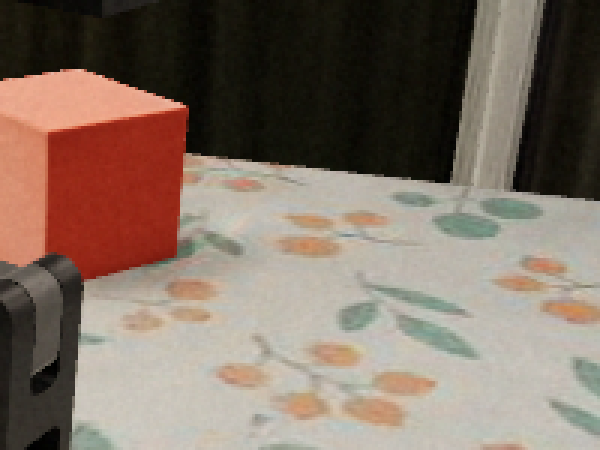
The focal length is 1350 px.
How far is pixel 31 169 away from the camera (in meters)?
0.54

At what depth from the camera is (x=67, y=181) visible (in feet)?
1.77

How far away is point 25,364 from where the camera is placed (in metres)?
0.25

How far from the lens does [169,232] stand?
593 mm

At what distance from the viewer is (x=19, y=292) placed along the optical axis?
0.25m

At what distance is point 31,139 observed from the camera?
534mm

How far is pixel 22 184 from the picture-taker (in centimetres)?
54.4

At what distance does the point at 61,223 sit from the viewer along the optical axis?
1.789 feet

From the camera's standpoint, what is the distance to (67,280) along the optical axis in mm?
263
